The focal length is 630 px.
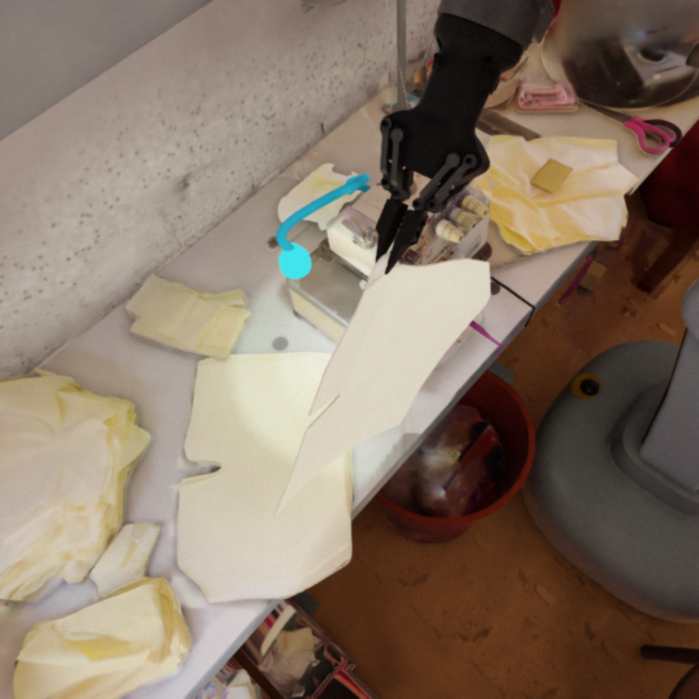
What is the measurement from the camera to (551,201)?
110.0 centimetres

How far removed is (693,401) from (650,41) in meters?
0.635

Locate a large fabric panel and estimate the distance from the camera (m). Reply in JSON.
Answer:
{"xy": [405, 347], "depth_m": 0.698}

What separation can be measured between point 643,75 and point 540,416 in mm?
845

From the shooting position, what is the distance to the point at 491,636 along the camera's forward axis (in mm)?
1406

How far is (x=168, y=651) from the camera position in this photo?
779mm

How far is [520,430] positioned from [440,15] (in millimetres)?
955

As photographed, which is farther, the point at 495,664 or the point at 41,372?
the point at 495,664

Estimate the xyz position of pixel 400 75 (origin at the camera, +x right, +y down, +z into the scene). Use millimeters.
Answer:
(97, -516, 1176)

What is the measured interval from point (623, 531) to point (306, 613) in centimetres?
70.0

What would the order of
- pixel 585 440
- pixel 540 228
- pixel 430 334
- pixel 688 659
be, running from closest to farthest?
1. pixel 430 334
2. pixel 540 228
3. pixel 688 659
4. pixel 585 440

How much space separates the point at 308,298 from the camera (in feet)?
3.080

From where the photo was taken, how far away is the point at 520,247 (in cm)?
106.2

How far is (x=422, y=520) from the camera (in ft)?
3.818

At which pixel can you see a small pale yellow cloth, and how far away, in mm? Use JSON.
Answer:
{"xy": [130, 541], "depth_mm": 865}

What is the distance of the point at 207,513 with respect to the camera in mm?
878

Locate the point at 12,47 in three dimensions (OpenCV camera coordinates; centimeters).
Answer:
(-39.5, -35.4, 73.3)

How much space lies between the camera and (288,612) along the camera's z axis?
49.29 inches

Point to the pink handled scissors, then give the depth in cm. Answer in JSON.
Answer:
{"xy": [622, 118], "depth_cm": 120.2}

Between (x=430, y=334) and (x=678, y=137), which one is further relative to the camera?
(x=678, y=137)
